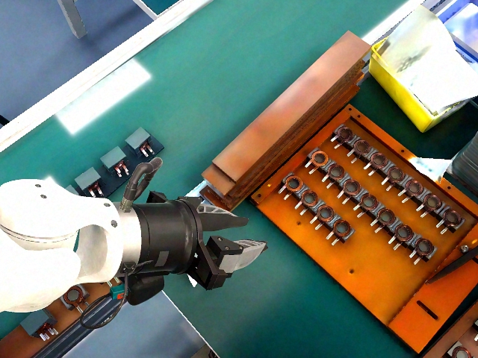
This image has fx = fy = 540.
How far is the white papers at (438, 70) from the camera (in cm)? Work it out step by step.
True size ≈ 16.3 cm
Edges: (396, 28), (469, 101)
Size in the image = √((469 - 396)² + (101 - 28)²) = 103 px
Distance from the camera = focal length × true size / size in the image = 540 × 16.3 / 103 = 85.5 cm
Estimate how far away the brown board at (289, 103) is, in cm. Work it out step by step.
True size ≈ 4.9 cm
Edges: (280, 94), (303, 117)
Size in the image = √((303 - 280)² + (117 - 94)²) = 33 px
Distance from the camera = focal length × true size / size in the image = 540 × 4.9 / 33 = 80.2 cm
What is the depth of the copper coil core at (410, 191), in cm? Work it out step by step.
True size ≈ 4.1 cm
Edges: (401, 202), (419, 182)
Size in the image = √((419 - 401)² + (202 - 182)²) = 27 px
Distance from the camera = focal length × true size / size in the image = 540 × 4.1 / 27 = 82.0 cm
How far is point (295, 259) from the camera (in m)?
0.784
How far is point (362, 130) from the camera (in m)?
0.852
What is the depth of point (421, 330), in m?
0.719
